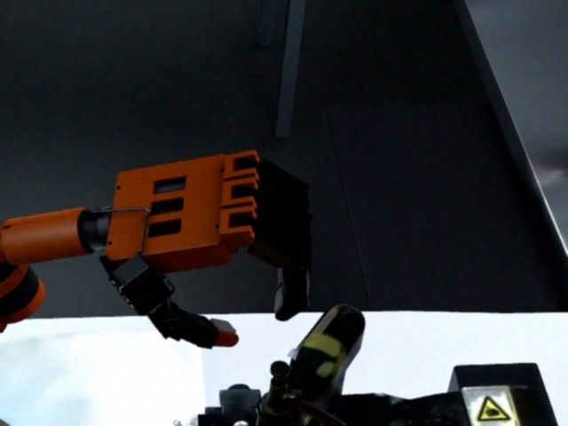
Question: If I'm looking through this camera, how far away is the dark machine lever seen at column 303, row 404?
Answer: Around 1.30 metres

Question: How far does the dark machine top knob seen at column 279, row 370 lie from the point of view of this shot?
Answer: Around 1.26 metres

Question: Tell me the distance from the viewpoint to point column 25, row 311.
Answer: Around 1.34 metres

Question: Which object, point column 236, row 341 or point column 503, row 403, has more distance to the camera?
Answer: Point column 503, row 403

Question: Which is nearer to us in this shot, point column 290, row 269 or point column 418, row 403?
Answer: Point column 290, row 269

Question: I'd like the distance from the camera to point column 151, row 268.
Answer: Around 1.20 metres

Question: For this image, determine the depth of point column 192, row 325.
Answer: Around 1.24 metres

